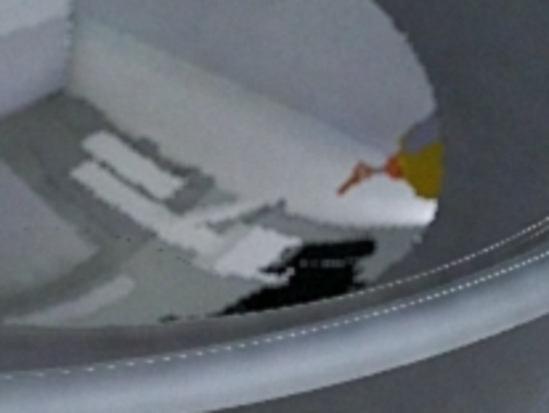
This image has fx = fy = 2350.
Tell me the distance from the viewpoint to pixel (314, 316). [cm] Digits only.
20.3

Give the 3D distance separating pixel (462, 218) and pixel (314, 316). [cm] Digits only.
8.9

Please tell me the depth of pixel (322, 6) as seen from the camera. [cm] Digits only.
31.1

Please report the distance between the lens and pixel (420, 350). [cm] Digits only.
19.1

